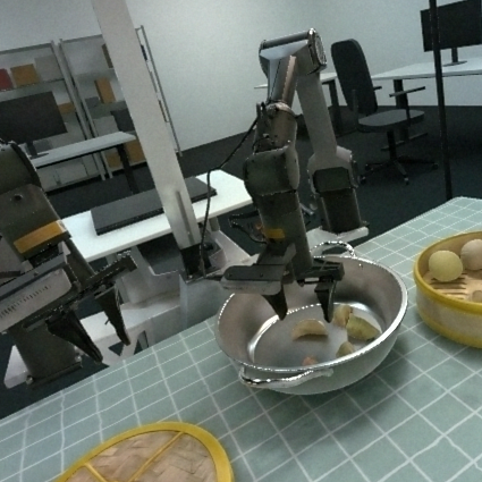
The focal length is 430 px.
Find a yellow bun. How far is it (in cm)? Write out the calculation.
Position in the image: (440, 262)
Edges: (428, 265), (462, 265)
Size in pixels = 462 - 428 = 34 px
Physical size ≈ 5.0 cm
Depth = focal length · physical size / size in pixels = 430 · 5.0 / 34 = 63.2 cm
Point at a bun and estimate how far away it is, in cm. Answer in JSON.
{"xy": [481, 258], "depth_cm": 66.9}
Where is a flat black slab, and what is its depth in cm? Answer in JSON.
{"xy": [142, 212], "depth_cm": 112.0}
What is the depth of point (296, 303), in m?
0.747
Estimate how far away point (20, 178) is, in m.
0.466
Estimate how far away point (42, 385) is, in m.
0.669
